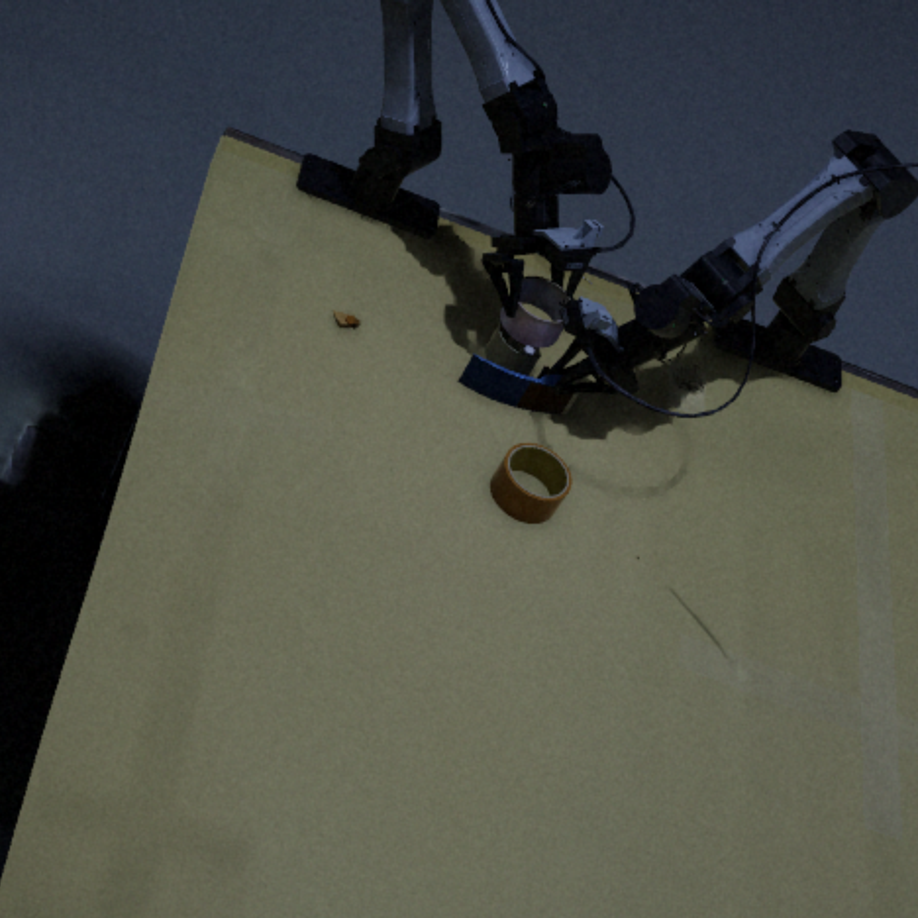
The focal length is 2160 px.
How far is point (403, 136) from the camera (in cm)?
279.9
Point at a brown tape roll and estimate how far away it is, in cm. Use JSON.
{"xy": [546, 459], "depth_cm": 269.7}
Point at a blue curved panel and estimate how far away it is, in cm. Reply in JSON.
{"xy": [489, 373], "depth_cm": 275.1}
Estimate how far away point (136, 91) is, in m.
4.214
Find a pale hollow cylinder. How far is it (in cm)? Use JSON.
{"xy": [522, 330], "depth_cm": 274.3}
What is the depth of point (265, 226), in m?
2.827
